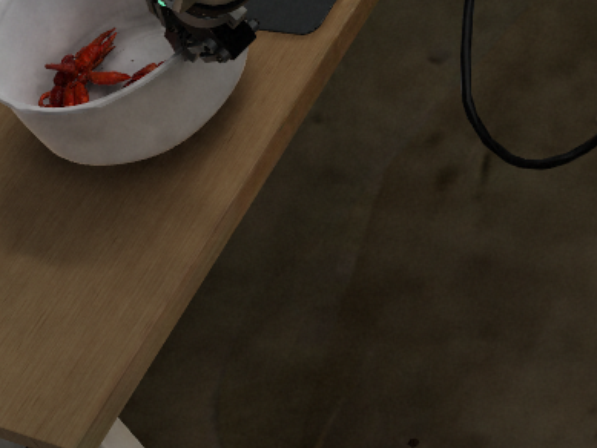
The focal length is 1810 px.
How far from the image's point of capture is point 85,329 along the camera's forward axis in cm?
142.0

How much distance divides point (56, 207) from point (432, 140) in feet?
3.37

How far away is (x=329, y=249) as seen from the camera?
2412mm

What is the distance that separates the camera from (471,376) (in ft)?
7.19

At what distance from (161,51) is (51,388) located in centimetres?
33.6

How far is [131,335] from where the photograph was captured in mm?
1397

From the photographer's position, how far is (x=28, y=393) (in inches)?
55.03

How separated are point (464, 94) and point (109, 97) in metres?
0.58

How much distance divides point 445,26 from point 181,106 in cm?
120.7

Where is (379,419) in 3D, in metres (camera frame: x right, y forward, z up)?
(0.099, 2.201, -0.238)

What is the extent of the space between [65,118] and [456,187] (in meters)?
1.04

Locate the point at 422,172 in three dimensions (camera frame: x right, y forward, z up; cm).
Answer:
(16.6, 243.8, 6.8)

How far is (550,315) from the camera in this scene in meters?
2.21

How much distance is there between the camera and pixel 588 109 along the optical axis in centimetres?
239.9

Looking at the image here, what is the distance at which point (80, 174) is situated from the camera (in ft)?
5.05

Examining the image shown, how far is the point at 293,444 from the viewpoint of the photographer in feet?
7.30

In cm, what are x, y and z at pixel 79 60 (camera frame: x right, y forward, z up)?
(-19.2, 158.1, 14.3)
